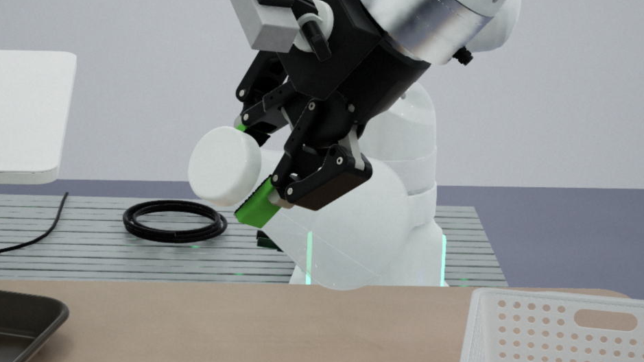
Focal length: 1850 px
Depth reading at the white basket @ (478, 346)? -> 142 centimeters
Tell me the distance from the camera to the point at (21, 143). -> 244 centimeters
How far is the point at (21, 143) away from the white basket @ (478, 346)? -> 115 centimeters
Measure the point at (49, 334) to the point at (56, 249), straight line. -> 62 centimeters
